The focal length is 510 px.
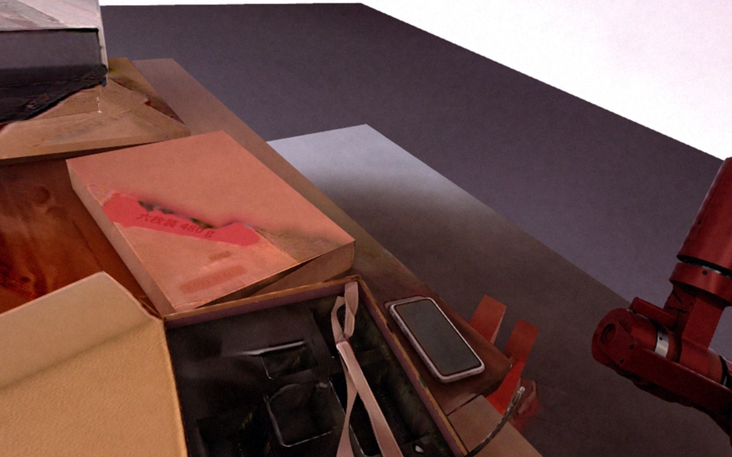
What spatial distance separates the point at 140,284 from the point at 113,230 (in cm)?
10.6

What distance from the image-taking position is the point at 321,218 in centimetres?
87.9

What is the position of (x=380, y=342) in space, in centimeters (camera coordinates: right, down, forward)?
(1.9, 14.6, 64.7)

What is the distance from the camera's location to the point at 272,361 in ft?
2.06

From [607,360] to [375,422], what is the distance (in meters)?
0.26

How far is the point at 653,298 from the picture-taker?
2113mm

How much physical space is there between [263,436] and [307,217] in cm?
41.8

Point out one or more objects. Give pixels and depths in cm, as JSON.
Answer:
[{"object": "open brown carton", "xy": [64, 354], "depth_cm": 59.6}, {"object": "salmon-pink box", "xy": [237, 228], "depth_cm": 82.6}, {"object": "pale pink ribbon", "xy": [363, 389], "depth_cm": 58.2}, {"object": "phone", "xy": [418, 322], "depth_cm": 76.9}]

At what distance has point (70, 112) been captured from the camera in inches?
41.37

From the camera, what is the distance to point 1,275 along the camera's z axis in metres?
0.76

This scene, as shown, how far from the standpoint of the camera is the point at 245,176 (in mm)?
963

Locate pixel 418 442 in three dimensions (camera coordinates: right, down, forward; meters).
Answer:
(0.056, 0.226, 0.535)

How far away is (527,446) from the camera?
624mm

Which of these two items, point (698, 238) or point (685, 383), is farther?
point (698, 238)

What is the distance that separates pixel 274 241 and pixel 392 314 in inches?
8.59

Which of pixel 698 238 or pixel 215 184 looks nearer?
pixel 698 238

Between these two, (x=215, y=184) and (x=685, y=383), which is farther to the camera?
(x=215, y=184)

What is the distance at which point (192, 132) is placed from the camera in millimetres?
1219
